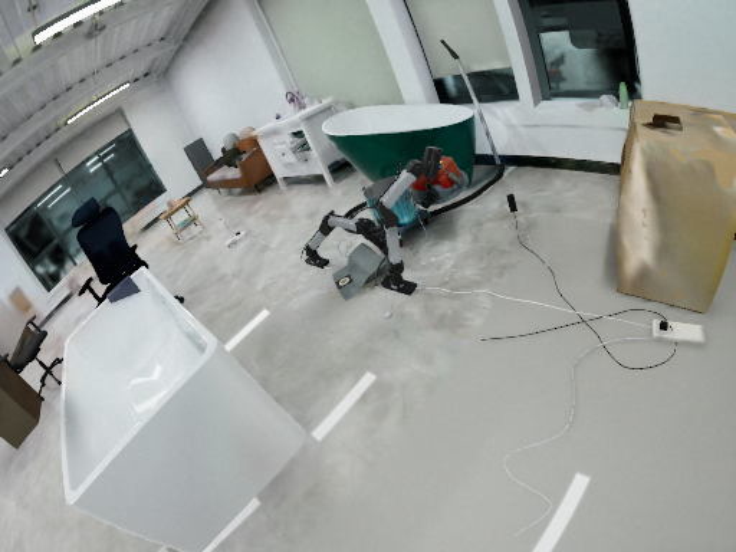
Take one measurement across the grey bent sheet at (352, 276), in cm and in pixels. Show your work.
True span ~ 28.7 cm
Opposite edges: (339, 290), (376, 253)
Apparent span = sqrt((376 - 339)**2 + (290 - 253)**2) = 52 px
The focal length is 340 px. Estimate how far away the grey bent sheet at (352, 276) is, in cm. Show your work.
Depth = focal length * true span / apparent span = 340 * 28.7 / 52 = 187.7 cm
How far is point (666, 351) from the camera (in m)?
0.858
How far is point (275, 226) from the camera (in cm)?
299.4
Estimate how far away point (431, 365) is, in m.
1.262
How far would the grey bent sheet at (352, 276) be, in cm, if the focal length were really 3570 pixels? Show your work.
Depth = focal length * true span / apparent span = 3570 * 28.7 / 52 = 1970.4 cm
